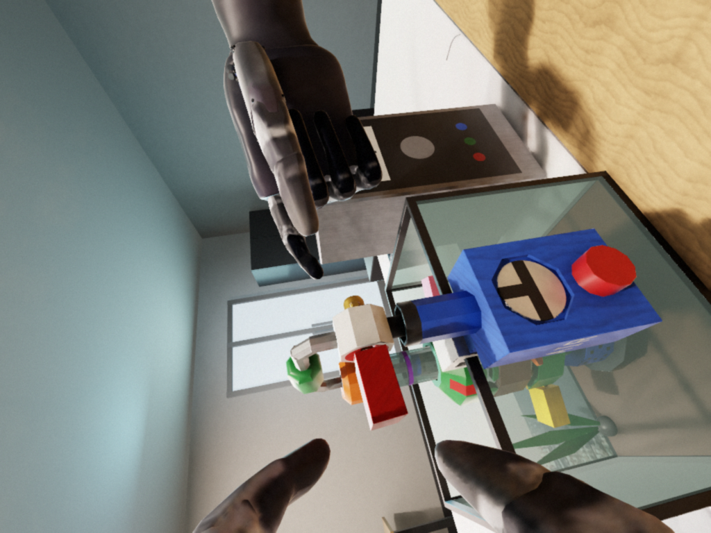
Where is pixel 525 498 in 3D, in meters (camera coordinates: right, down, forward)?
(0.041, 0.056, 0.076)

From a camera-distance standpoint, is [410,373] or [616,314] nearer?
[616,314]

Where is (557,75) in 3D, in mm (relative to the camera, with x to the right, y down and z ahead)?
(174, -164, 272)

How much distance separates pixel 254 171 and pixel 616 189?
25.8 centimetres

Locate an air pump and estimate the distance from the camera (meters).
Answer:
(505, 281), 0.142 meters

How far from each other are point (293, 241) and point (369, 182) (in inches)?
2.52

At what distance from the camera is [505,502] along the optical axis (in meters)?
0.077

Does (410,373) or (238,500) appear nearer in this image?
(238,500)

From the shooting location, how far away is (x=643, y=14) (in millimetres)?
201

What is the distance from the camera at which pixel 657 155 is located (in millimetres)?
206

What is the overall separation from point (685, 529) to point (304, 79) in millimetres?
405

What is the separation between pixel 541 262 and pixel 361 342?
9.3 cm

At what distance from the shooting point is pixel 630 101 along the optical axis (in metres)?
0.216

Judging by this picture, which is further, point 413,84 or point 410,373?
point 413,84

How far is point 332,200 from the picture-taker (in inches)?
8.75

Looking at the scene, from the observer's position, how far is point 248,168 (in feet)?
0.691

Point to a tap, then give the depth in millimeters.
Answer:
[376,360], 121 millimeters

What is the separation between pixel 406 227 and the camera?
246 millimetres

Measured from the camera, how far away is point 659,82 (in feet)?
0.650
